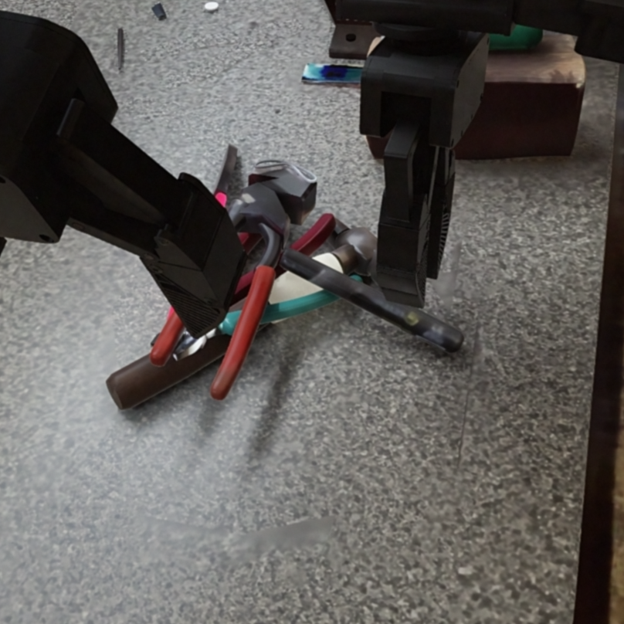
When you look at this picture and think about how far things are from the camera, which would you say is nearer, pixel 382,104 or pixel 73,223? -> pixel 73,223
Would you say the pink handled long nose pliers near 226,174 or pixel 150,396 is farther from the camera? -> pink handled long nose pliers near 226,174
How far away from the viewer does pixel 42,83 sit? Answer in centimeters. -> 26.0
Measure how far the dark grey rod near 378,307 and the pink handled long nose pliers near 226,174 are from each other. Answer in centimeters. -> 19.4
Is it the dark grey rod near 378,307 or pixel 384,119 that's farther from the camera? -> dark grey rod near 378,307
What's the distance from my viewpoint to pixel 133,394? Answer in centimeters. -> 58.3
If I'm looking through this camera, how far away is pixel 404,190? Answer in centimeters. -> 50.9
